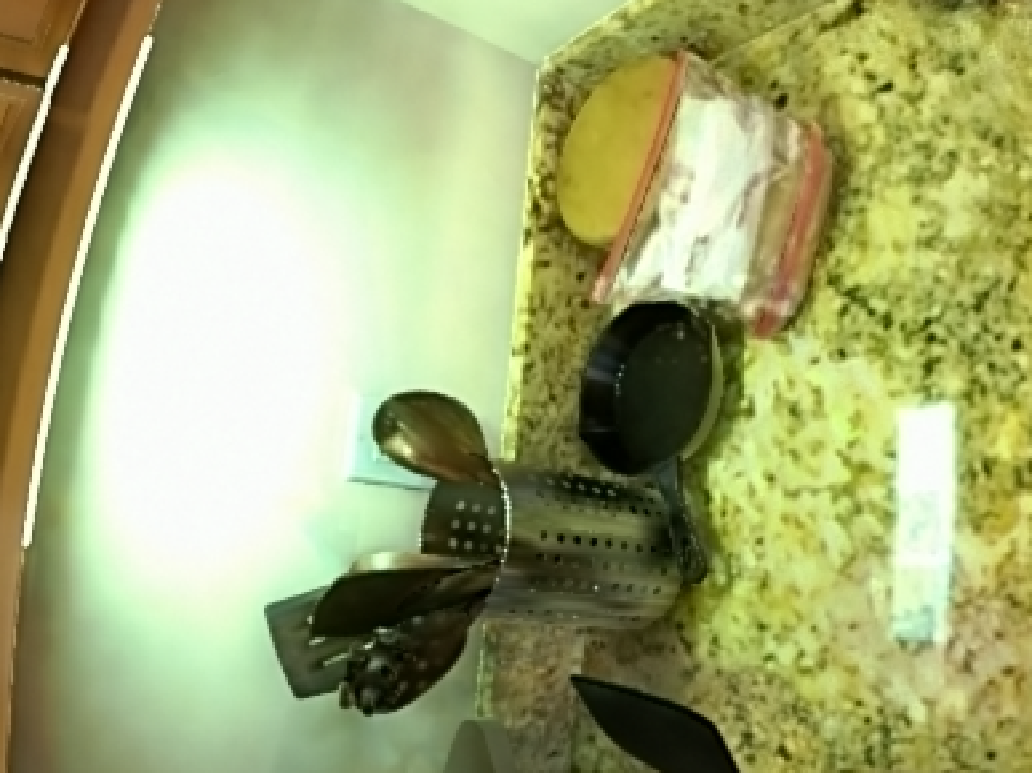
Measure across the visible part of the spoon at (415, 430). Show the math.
True size ≈ 8.4 cm
Edge pixels: (373, 420), (487, 448)
Size in the image = sqrt((487 - 373)^2 + (448 - 420)^2) = 117 px
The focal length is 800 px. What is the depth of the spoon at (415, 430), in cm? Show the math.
Distance from the camera = focal length * true size / size in the image = 800 * 8.4 / 117 = 57.4 cm
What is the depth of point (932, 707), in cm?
42.2
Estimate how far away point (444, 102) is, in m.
0.69
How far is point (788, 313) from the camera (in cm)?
56.0
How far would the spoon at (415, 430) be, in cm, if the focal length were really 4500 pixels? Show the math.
Distance from the camera = focal length * true size / size in the image = 4500 * 8.4 / 117 = 323.1 cm
